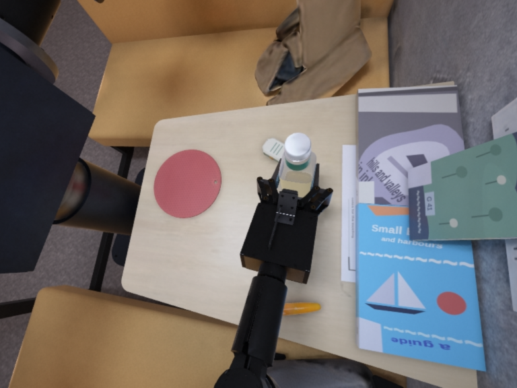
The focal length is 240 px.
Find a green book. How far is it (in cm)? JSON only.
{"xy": [461, 189], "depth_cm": 36.5}
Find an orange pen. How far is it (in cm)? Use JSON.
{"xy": [295, 308], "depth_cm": 45.6}
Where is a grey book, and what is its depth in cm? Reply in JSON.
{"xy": [381, 130], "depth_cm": 50.5}
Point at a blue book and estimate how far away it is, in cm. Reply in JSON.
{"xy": [427, 317], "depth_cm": 40.7}
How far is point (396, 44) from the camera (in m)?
0.94
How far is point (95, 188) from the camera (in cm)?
51.4
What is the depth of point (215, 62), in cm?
105.6
